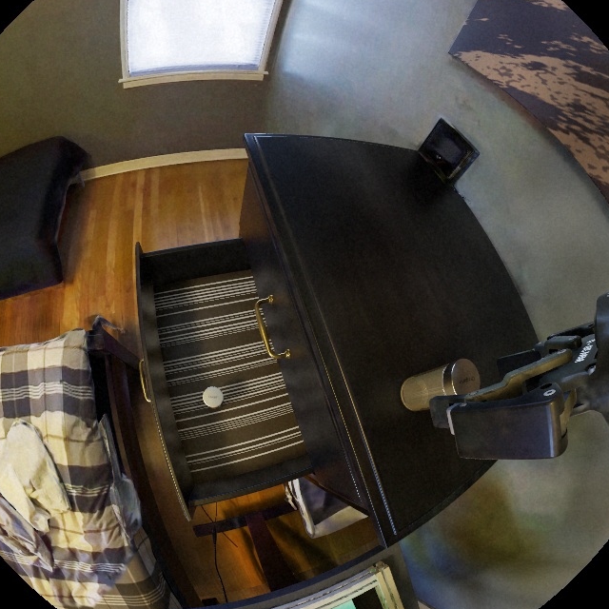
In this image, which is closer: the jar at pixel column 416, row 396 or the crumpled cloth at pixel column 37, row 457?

The jar.

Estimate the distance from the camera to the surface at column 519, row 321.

434 millimeters.

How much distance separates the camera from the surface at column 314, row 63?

958 millimeters.

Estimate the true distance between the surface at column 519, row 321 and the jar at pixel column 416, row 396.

360 millimeters.

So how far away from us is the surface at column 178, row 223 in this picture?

1658 millimeters.

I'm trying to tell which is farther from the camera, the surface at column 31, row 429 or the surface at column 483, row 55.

The surface at column 31, row 429.

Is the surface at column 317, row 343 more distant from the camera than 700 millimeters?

No.

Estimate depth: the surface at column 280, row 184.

389 millimeters.

